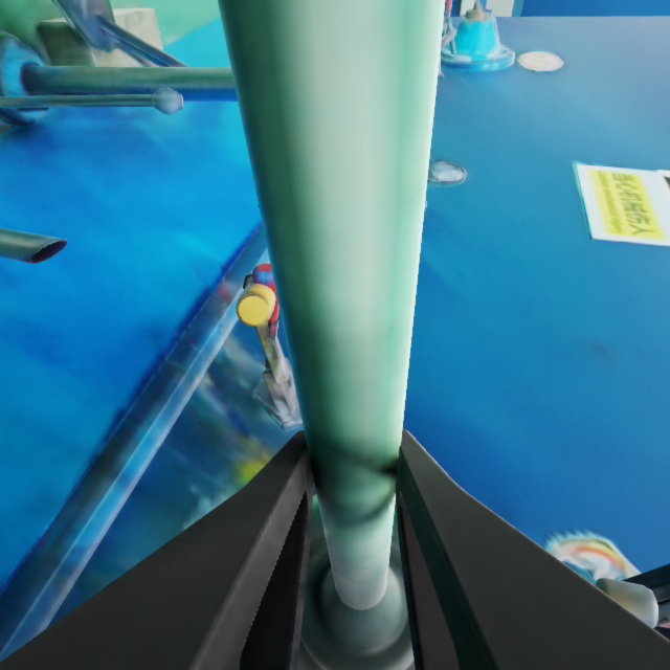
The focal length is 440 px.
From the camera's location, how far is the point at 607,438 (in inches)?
10.79

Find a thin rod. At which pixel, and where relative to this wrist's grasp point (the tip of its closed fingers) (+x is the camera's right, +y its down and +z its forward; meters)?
[158,98], offset (-0.189, -0.276, 0.351)

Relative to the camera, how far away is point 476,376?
31.3cm

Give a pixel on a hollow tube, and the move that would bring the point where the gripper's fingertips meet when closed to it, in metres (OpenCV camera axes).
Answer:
(9, 249), offset (-0.233, -0.089, 0.199)

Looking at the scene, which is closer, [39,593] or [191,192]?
[39,593]

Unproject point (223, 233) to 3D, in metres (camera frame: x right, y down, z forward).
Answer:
(-0.105, -0.095, 0.417)

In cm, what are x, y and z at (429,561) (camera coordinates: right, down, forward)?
(1.4, 3.4, 6.5)

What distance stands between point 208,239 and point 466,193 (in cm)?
28.1

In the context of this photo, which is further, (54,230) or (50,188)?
(50,188)

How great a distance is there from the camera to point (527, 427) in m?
0.28

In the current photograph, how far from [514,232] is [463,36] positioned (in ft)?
1.77

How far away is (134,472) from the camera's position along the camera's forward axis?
0.874ft

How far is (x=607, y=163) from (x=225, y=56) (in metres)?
0.70

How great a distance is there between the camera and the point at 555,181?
494mm

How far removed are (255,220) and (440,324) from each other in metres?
0.21

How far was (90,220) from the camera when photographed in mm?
446

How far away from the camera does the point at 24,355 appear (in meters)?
0.32

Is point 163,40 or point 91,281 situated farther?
point 163,40

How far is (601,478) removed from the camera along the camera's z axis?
0.26 meters
